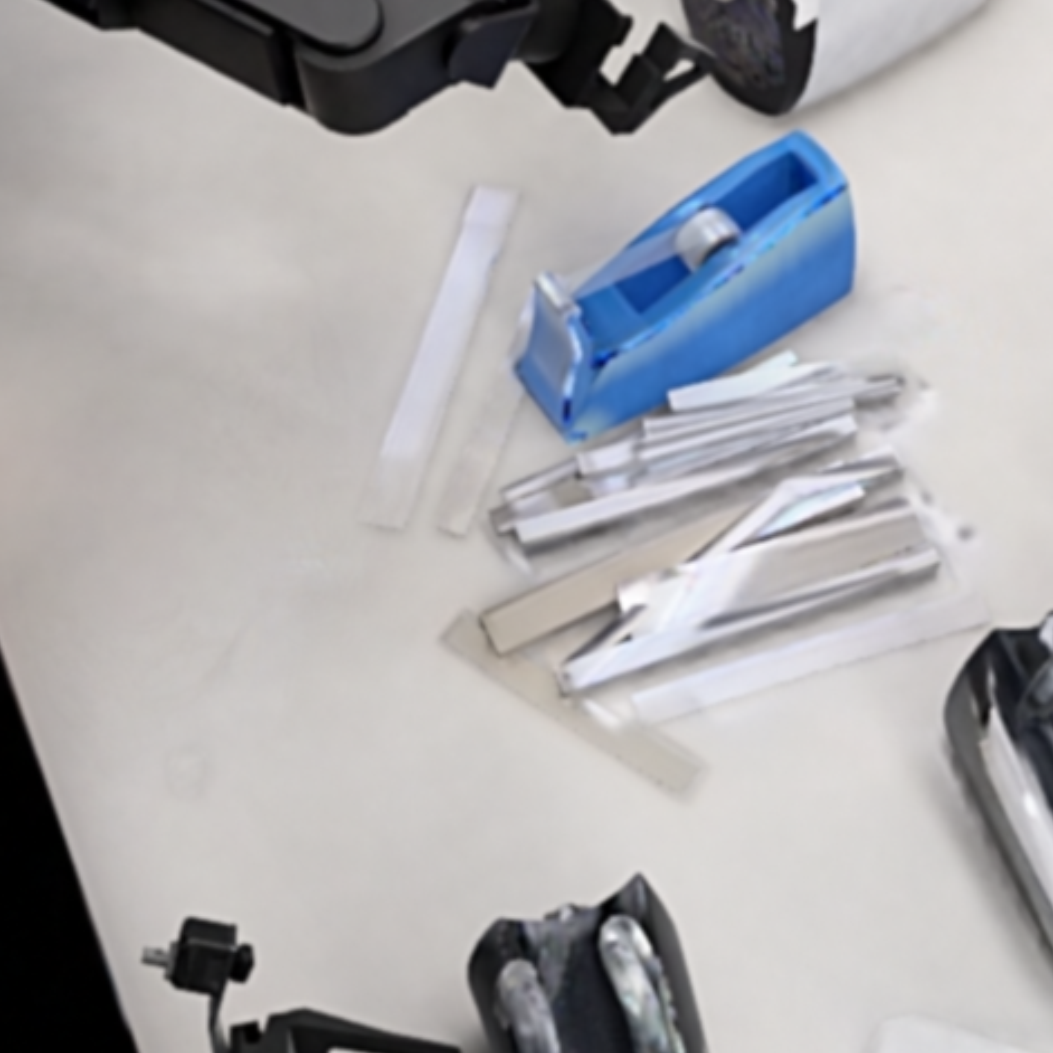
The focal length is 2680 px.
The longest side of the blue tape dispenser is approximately 23 centimeters.
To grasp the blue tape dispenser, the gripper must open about 10 centimeters.
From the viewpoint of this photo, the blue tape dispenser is 160 centimeters away.
